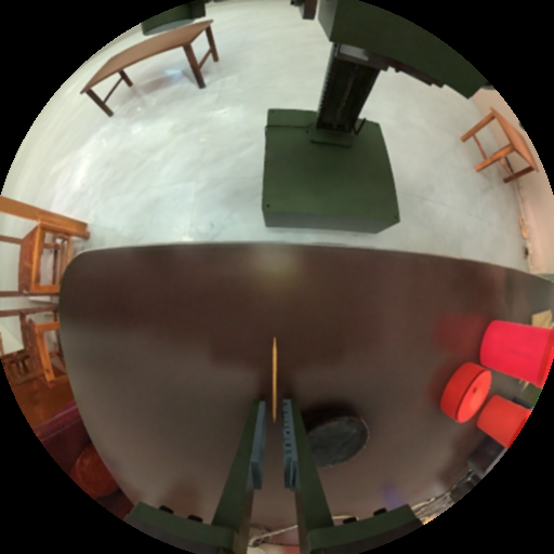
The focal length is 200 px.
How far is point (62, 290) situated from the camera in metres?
0.11

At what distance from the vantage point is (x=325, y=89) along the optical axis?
15.61 inches

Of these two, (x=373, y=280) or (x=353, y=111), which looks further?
(x=353, y=111)

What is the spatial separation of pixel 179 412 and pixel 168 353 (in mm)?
47

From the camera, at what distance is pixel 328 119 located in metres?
0.56

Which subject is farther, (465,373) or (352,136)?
(352,136)

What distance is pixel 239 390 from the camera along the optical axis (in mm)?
105

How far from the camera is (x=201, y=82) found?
2.814 feet

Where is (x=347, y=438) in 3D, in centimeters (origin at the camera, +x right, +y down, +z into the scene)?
(4.5, 10.2, 9.1)

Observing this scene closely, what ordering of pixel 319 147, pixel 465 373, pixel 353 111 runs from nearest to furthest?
pixel 465 373
pixel 353 111
pixel 319 147

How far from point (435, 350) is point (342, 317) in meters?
0.08

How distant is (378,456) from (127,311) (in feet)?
0.74

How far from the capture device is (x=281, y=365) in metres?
0.11

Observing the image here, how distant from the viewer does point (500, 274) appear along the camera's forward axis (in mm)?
107

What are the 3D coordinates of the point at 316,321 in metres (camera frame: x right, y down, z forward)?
(0.022, 0.025, 0.106)

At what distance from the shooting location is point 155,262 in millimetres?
108

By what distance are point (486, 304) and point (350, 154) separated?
73.1cm
